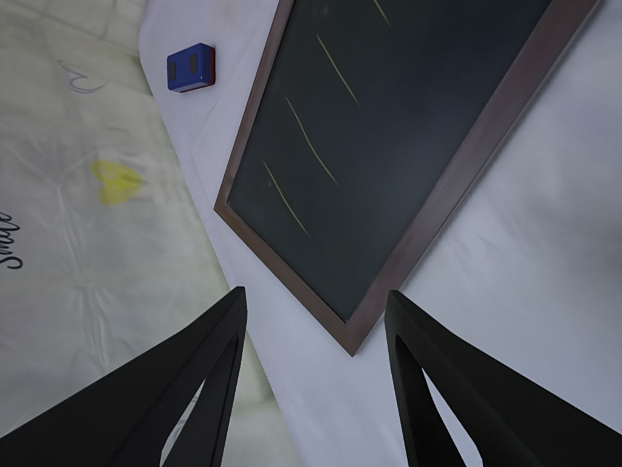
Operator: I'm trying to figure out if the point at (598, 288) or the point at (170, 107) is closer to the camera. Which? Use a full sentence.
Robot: Of the two, the point at (598, 288) and the point at (170, 107), the one nearest the camera is the point at (598, 288).
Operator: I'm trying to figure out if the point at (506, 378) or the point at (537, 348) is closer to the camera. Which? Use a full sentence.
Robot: Of the two, the point at (506, 378) and the point at (537, 348), the one nearest the camera is the point at (506, 378).
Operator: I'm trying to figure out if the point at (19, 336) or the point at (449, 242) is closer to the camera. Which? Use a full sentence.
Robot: Of the two, the point at (19, 336) and the point at (449, 242), the one nearest the camera is the point at (449, 242).
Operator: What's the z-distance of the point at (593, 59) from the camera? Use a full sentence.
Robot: Looking through the camera, the point at (593, 59) is about 21cm away.
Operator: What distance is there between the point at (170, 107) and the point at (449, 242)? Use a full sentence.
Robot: The 3D distance between the point at (170, 107) and the point at (449, 242) comes to 52cm.
